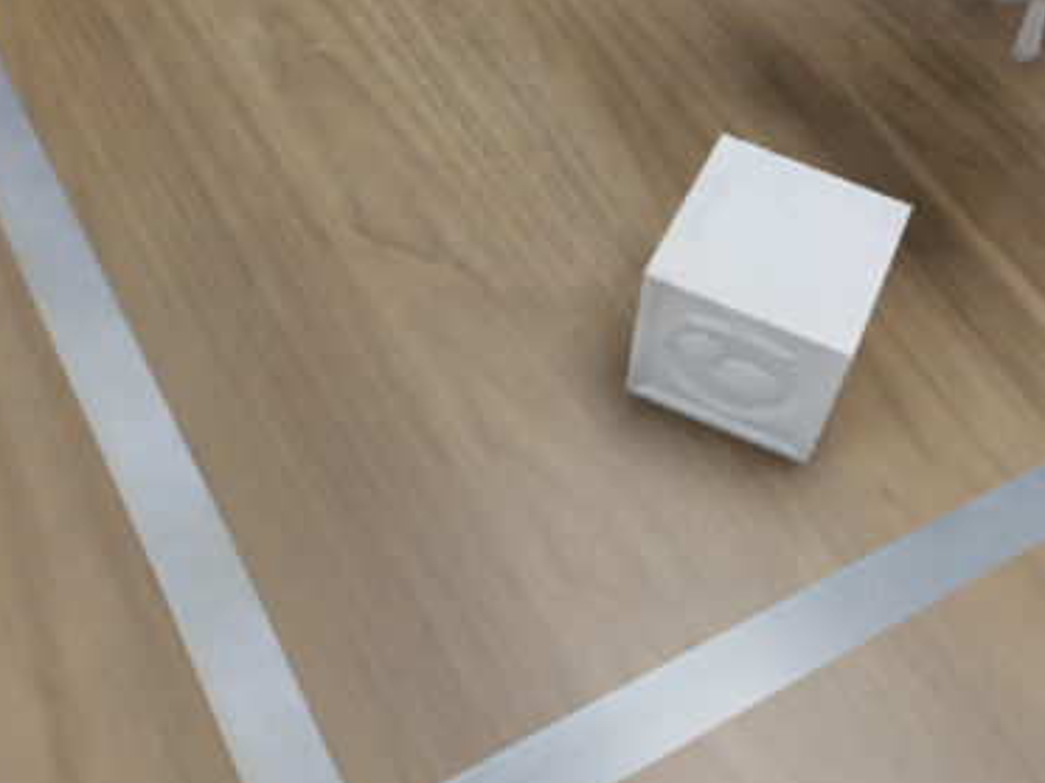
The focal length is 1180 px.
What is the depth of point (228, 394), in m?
0.304
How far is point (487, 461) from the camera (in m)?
0.303
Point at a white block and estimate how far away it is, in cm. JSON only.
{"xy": [714, 307], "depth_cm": 27.8}
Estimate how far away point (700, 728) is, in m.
0.271
